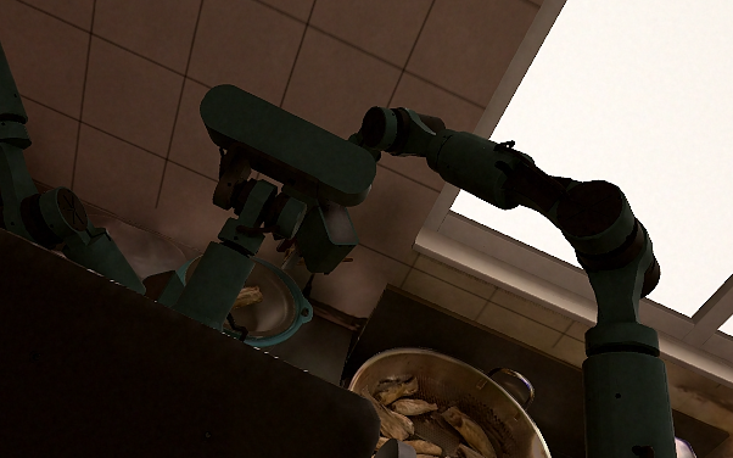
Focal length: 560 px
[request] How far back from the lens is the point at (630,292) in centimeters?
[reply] The depth is 48 cm.
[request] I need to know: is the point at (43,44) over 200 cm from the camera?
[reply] No.
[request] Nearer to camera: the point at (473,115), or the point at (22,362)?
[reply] The point at (22,362), I think.
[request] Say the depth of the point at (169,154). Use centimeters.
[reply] Maybe 100 cm.
